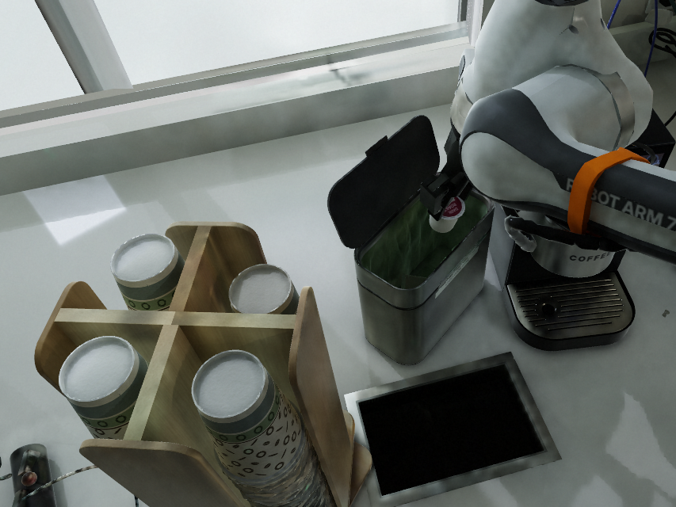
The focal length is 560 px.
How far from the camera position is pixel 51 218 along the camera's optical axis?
1260mm

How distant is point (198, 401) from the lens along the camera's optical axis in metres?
0.451

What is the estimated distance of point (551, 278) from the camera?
0.978m

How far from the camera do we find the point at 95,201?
4.201ft

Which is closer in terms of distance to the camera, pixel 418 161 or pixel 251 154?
pixel 418 161

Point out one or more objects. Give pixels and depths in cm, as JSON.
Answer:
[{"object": "gadget", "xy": [30, 475], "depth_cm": 82.6}, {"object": "coffeemaker drip tray", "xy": [567, 316], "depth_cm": 92.3}]

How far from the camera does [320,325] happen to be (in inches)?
21.64

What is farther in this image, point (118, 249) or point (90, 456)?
point (118, 249)

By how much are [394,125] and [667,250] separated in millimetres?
1021

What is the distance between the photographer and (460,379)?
92.8cm

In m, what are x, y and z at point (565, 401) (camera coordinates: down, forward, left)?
(0.234, 0.872, -0.360)

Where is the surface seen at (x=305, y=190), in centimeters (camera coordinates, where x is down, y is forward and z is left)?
(-13.9, 123.5, 7.1)

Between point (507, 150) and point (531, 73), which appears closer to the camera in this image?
point (507, 150)

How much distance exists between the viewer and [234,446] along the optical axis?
0.467 metres

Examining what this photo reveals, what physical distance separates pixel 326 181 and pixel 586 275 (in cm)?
63.3

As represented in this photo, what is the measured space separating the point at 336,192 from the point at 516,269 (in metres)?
0.375

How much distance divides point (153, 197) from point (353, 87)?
1.696ft

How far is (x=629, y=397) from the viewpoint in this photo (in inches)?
34.02
